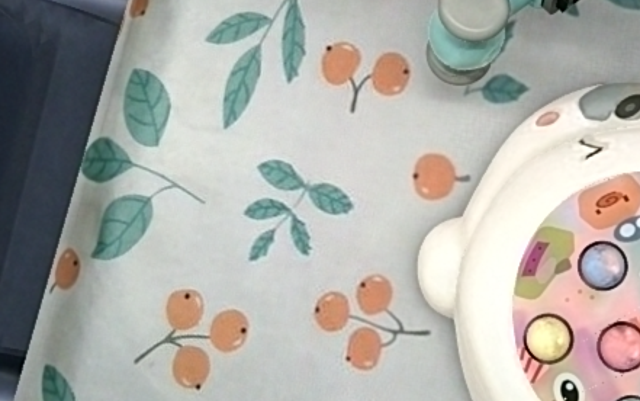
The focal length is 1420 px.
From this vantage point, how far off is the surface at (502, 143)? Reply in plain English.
About 78.8 centimeters.
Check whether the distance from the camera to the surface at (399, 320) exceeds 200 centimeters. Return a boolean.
false
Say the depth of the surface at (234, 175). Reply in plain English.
Approximately 81.0 centimeters.
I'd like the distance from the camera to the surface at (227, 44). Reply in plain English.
It's roughly 82.0 centimeters from the lens.
